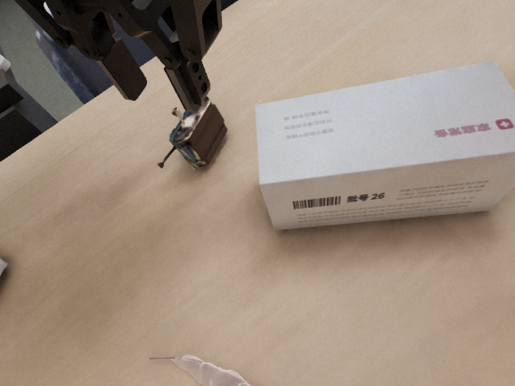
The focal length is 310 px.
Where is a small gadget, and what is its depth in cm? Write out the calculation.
Pixel: (204, 128)
Opposite edges: (172, 129), (220, 142)
Span in the image = sqrt((220 - 172)^2 + (142 - 129)^2) = 50 px
True span ≈ 4.2 cm
Depth = focal length * true span / span in the image = 310 * 4.2 / 50 = 26.0 cm
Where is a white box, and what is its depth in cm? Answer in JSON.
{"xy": [423, 139], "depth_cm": 15.1}
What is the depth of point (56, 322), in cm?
22.0
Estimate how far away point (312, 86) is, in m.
0.27
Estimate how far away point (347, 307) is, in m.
0.18
